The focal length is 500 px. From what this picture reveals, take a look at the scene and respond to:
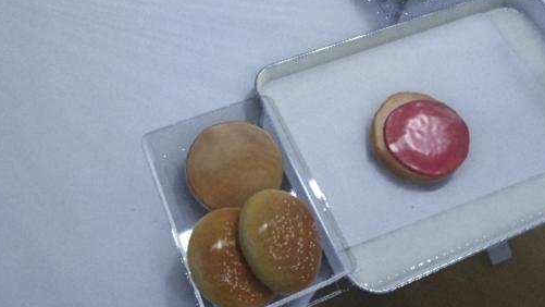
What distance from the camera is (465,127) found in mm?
529

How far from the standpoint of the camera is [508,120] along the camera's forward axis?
568 millimetres

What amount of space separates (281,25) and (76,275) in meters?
0.360

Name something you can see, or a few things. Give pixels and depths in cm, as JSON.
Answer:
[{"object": "white tray", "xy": [522, 200], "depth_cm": 53.1}, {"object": "bun", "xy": [388, 162], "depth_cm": 51.5}, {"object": "tomato slice", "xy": [435, 148], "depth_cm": 51.5}]

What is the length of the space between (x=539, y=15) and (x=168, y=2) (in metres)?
0.448

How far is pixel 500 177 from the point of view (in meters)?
0.537

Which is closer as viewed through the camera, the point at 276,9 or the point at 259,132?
the point at 259,132

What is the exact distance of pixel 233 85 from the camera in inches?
22.02

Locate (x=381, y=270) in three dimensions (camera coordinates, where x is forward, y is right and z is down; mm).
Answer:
(486, 100, 109)

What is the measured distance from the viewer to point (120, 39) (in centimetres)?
57.2

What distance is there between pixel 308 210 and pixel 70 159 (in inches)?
9.79

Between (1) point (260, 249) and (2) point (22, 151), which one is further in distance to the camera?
(2) point (22, 151)

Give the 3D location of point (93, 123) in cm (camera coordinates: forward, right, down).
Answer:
(52.3, -19.3, -3.2)

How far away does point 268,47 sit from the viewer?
1.923 feet

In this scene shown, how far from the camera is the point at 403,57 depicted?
1.942 ft

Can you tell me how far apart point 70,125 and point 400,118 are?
0.347 metres

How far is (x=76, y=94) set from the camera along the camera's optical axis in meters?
0.536

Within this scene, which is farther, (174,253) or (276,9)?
(276,9)
